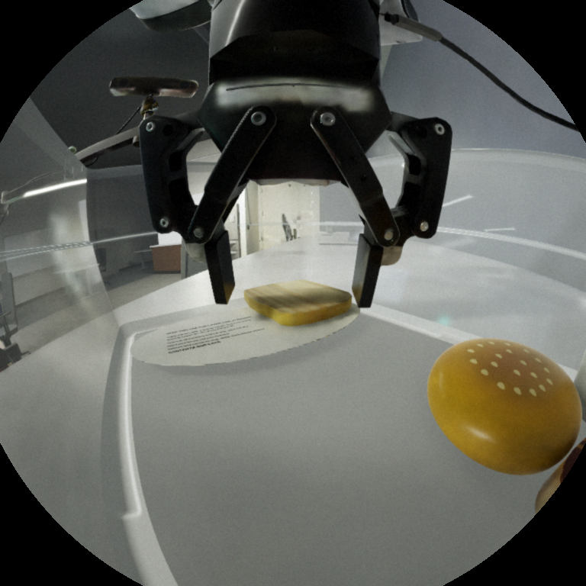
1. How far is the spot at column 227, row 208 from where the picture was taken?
4.4 inches
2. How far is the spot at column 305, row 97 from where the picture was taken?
2.5 inches
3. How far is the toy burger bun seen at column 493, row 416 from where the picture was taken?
1.4 inches
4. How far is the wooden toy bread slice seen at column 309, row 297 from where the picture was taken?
5.7 inches
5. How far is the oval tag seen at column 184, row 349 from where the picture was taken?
3.9 inches
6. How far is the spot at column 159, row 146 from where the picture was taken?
2.8 inches
